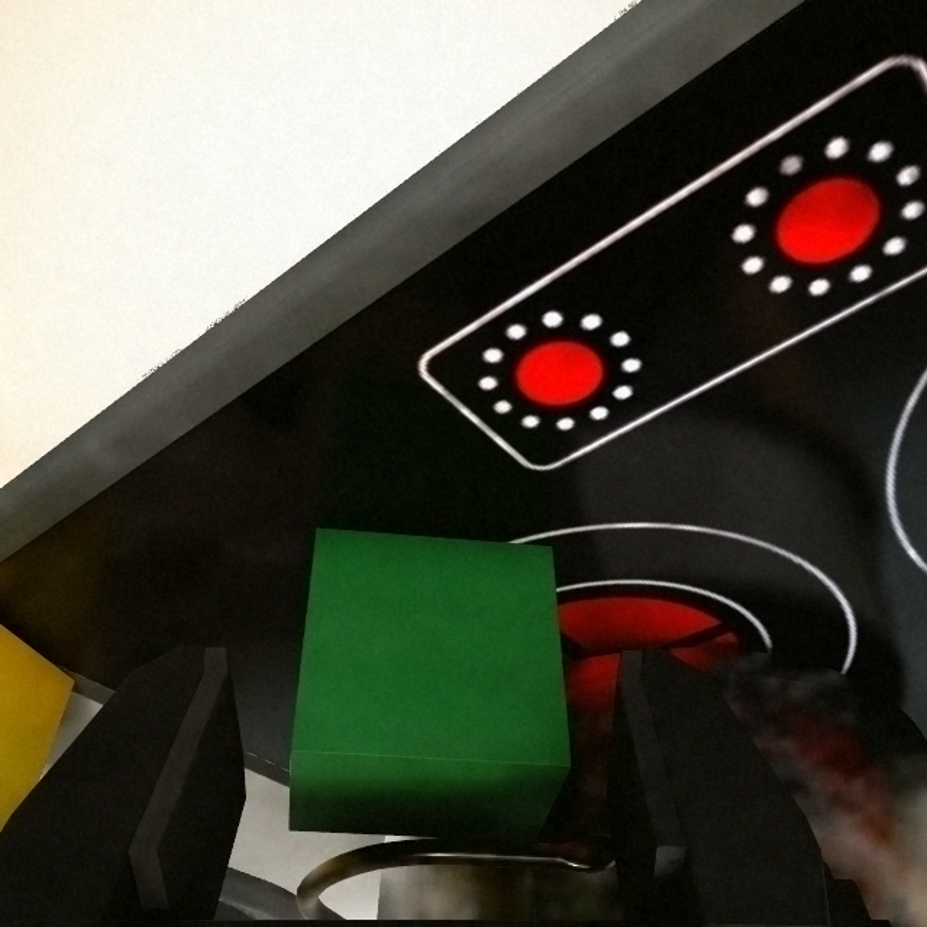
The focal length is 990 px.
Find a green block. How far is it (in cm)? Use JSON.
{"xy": [403, 658], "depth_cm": 14.0}
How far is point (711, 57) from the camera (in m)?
0.099
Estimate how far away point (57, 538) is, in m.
0.155
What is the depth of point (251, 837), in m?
0.252
